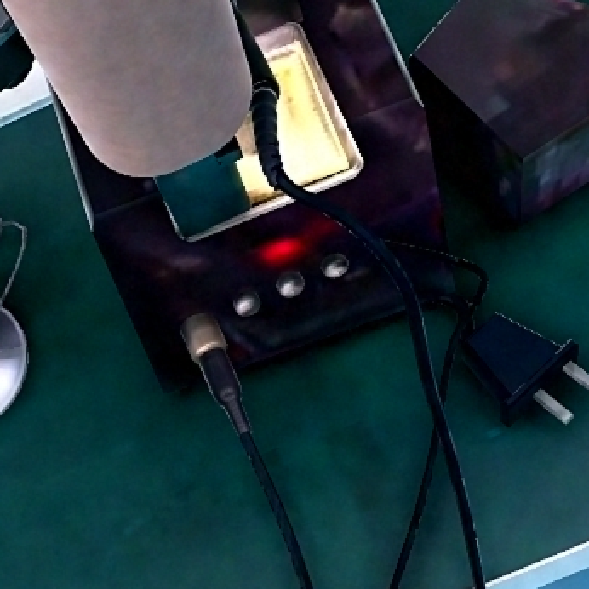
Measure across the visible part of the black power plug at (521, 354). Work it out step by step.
Real size ≈ 5.2 cm
Edge pixels: (495, 312), (565, 425)
Size in the image = √((565 - 495)² + (425 - 312)²) = 133 px
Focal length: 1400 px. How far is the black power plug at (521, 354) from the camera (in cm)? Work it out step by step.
Distance from the camera = focal length · real size / size in the image = 1400 · 5.2 / 133 = 54.7 cm
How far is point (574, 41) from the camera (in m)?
0.56
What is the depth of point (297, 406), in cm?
58.2
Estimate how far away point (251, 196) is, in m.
0.49
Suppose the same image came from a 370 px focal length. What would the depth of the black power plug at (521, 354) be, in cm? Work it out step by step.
Distance from the camera = focal length · real size / size in the image = 370 · 5.2 / 133 = 14.5 cm
